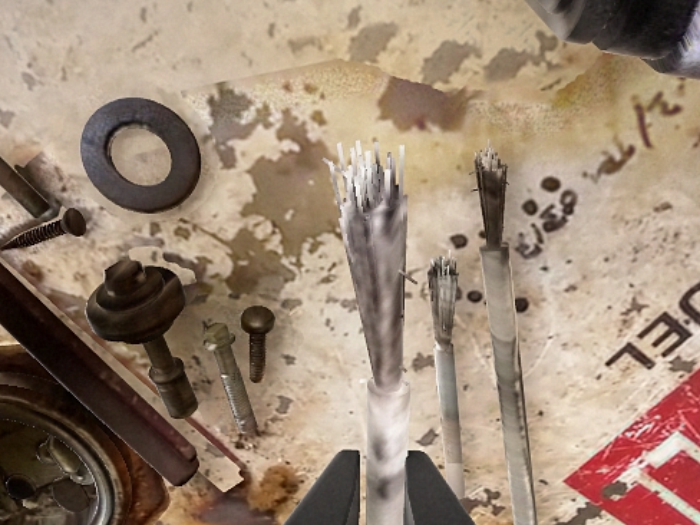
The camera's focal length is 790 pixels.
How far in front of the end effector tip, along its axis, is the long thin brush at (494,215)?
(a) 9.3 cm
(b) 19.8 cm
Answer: a
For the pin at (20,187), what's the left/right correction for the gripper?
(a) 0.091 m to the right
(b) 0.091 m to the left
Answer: b
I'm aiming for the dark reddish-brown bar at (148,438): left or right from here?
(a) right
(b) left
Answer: b
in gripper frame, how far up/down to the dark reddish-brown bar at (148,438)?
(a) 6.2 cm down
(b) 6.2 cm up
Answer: a
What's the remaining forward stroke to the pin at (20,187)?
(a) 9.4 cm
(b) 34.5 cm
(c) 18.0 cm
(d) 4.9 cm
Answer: a
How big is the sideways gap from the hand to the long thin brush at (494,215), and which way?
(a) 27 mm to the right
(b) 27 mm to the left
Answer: a
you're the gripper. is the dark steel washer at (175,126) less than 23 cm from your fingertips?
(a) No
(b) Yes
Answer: b
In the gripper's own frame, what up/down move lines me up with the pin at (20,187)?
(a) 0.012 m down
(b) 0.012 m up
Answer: b
